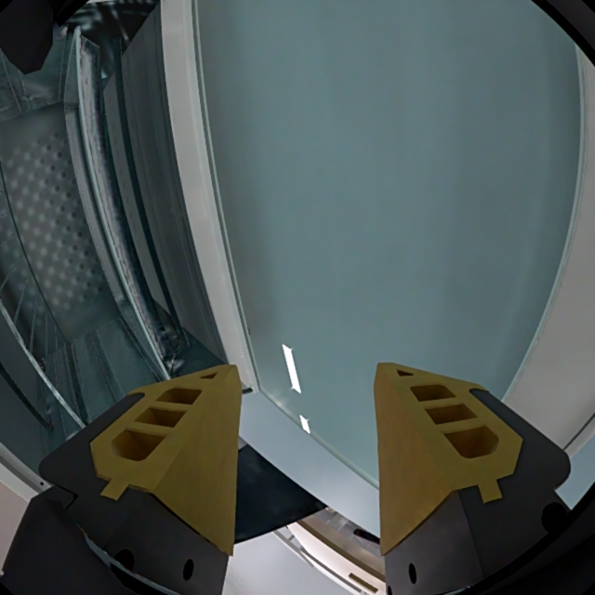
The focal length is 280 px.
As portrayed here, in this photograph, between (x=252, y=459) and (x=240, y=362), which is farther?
(x=252, y=459)

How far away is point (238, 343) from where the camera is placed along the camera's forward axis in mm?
210

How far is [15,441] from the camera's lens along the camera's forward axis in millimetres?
124

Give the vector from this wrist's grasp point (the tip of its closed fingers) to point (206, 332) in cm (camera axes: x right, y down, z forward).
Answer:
(-9.0, 0.7, 16.6)

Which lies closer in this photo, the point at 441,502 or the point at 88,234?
the point at 441,502

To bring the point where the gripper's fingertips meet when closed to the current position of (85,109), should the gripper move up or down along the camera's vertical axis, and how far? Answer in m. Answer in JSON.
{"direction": "up", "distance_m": 0.143}

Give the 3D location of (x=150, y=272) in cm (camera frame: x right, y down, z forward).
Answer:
(-19.5, -3.3, 34.1)

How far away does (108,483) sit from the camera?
1.26 inches

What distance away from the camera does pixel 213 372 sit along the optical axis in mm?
84

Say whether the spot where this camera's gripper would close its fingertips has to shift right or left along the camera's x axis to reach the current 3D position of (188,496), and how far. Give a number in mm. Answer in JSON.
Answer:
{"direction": "left", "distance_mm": 25}

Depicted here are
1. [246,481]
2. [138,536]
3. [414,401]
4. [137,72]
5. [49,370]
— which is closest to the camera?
[138,536]

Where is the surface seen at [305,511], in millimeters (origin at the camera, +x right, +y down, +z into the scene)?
(32, 859, 911)

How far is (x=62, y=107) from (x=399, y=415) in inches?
17.13

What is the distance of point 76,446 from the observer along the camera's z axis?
0.039m

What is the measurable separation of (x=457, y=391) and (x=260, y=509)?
1.200 meters

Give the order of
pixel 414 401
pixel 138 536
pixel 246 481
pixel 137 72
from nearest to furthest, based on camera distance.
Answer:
pixel 138 536 → pixel 414 401 → pixel 137 72 → pixel 246 481

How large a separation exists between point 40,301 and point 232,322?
30.1 cm

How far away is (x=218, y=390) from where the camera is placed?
0.071 meters

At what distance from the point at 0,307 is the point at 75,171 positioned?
0.219 meters

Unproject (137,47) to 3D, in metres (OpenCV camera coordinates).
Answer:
(-0.130, -0.203, 0.140)

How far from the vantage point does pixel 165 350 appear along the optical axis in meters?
0.226

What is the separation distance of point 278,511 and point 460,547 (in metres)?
1.212

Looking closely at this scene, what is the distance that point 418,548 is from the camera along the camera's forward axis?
1.52 inches

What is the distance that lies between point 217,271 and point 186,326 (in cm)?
15.7

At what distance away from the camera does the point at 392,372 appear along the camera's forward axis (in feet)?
0.263

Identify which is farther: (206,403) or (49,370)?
(49,370)

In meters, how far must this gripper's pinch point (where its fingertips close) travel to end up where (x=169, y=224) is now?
0.185
